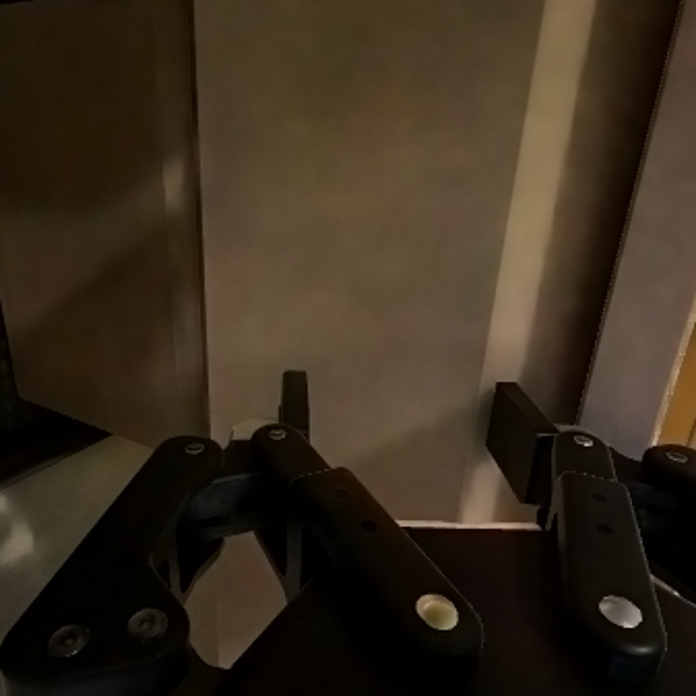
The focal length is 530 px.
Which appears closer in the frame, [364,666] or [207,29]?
[364,666]

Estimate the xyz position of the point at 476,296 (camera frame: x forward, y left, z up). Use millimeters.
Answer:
(154, -36, 14)

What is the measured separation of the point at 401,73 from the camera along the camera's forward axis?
0.145 metres

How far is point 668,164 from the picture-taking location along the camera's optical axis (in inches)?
4.99

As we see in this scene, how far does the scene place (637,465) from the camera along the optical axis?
0.129 metres

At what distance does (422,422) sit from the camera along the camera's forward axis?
0.174m

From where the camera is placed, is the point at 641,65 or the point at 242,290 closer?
the point at 641,65

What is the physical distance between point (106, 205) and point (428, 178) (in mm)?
381

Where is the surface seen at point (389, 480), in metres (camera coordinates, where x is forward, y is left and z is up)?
(0.186, -0.014, -0.046)

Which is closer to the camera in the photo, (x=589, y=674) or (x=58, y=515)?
(x=589, y=674)

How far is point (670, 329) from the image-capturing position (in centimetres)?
13.7

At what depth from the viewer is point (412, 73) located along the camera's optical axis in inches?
5.66

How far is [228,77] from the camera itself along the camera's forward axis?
167 mm

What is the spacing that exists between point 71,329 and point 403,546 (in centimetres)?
52.2

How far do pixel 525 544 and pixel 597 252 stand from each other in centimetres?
8.9

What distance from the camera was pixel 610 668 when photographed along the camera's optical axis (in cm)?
7.0

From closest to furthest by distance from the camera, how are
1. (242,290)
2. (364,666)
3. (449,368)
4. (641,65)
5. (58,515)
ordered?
(364,666)
(641,65)
(449,368)
(242,290)
(58,515)

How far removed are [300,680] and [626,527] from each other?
0.059 meters

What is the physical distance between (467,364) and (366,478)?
58mm

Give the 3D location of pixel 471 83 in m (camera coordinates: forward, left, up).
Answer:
(0.139, -0.031, 0.067)

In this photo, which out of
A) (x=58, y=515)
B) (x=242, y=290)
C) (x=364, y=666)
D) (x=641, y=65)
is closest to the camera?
(x=364, y=666)

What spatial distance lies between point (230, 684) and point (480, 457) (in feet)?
0.390

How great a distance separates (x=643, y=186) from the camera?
130 millimetres
